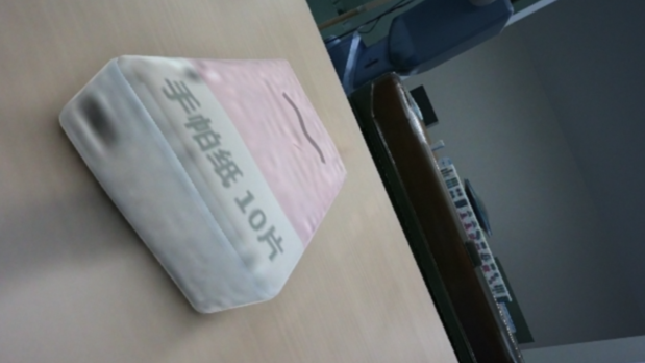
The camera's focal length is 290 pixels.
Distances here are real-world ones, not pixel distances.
(1) Determine the distance from the spot at pixel 251,0 to the spot at pixel 330,107.
Solution: 8.8 cm
(2) Say whether the spot at pixel 251,0 sits closer to the lens than the spot at pixel 321,353 does. Reply YES or NO.
Solution: NO
(3) Tell me the distance between the spot at pixel 261,94 and the spot at pixel 99,54.
Solution: 3.8 cm
(4) Does the spot at pixel 330,107 or the spot at pixel 325,170 sit farther from the camera?
Solution: The spot at pixel 330,107
(5) how far is it the spot at pixel 321,353 to the spot at pixel 325,170
Solution: 6.3 cm
(6) Camera-wise, the spot at pixel 185,137 or the spot at pixel 261,94, which is closer?
Solution: The spot at pixel 185,137
(7) Depth estimate for the spot at pixel 99,54, please.
Solution: 6.9 cm
